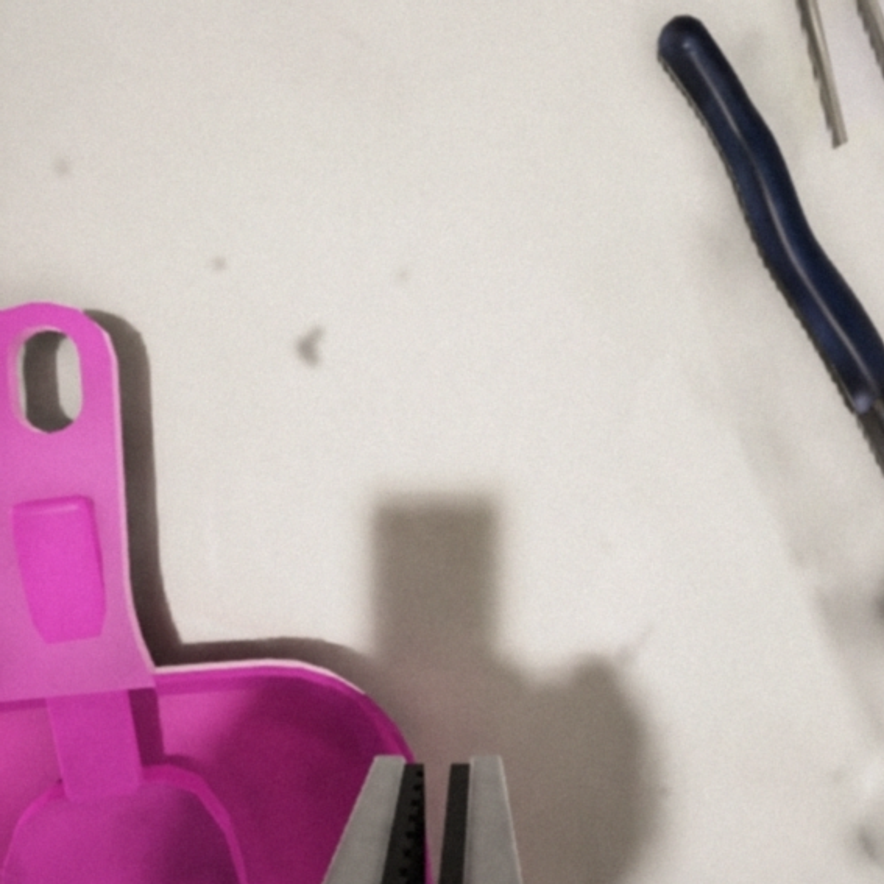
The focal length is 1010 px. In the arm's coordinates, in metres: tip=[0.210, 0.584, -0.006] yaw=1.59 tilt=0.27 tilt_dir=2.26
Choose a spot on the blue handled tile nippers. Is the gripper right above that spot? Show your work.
Blue handled tile nippers: pixel (746, 137)
Spot straight below the gripper: (403, 746)
Error right in the picture ≈ 0.077 m
Error up in the picture ≈ 0.125 m
Picture right, in the arm's axes = (cos(yaw), sin(yaw)) = (cos(1.59), sin(1.59)) = (-0.019, 1.000)
Picture up, in the arm's axes = (-sin(yaw), cos(yaw)) = (-1.000, -0.019)
Move = error right × picture right + error up × picture up = 0.077 × (-0.019, 1.000) + 0.125 × (-1.000, -0.019) = (-0.126, 0.075) m
Target = tip + move = (0.210, 0.584) + (-0.126, 0.075) = (0.084, 0.659) m
Distance to move = √((-0.126)² + 0.075²) = 0.147 m
Lined up (within 0.02 m)? 0.147 ≥ 0.02, so no
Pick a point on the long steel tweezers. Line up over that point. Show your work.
Long steel tweezers: pixel (817, 36)
Spot straight below the gripper: (403, 746)
Error right in the picture ≈ 0.096 m
Error up in the picture ≈ 0.149 m
Picture right, in the arm's axes = (cos(yaw), sin(yaw)) = (cos(1.59), sin(1.59)) = (-0.019, 1.000)
Picture up, in the arm's axes = (-sin(yaw), cos(yaw)) = (-1.000, -0.019)
Move = error right × picture right + error up × picture up = 0.096 × (-0.019, 1.000) + 0.149 × (-1.000, -0.019) = (-0.151, 0.093) m
Target = tip + move = (0.210, 0.584) + (-0.151, 0.093) = (0.059, 0.677) m
Distance to move = √((-0.151)² + 0.093²) = 0.177 m
Lined up before the move (within 0.02 m)? 0.177 ≥ 0.02, so no
